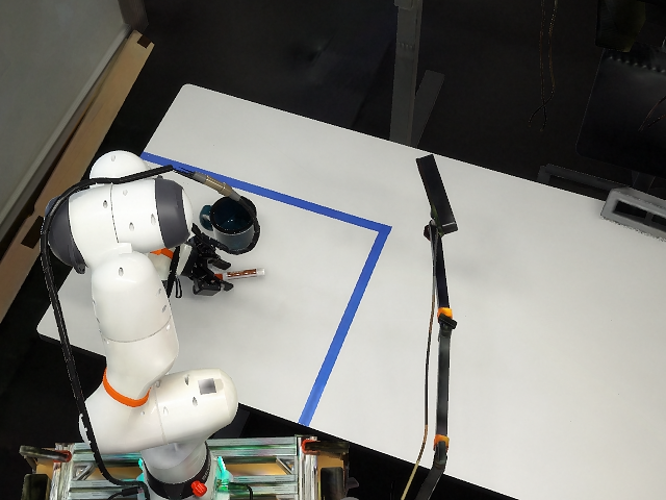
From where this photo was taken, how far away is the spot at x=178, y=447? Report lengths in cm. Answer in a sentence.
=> The distance between the lens and the spot at x=178, y=447 is 158 centimeters.
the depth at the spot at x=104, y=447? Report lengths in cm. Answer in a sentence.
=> The camera sees the spot at x=104, y=447 at a depth of 149 centimeters.
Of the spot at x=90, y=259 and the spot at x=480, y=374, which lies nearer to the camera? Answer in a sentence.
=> Depth-wise, of the spot at x=90, y=259 and the spot at x=480, y=374, the nearer is the spot at x=90, y=259.
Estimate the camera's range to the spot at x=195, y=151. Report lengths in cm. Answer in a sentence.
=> From where the picture was taken, the spot at x=195, y=151 is about 229 centimeters away.
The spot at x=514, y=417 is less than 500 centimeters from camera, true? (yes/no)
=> yes
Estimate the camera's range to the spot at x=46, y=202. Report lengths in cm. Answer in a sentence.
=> The distance between the lens and the spot at x=46, y=202 is 311 centimeters.
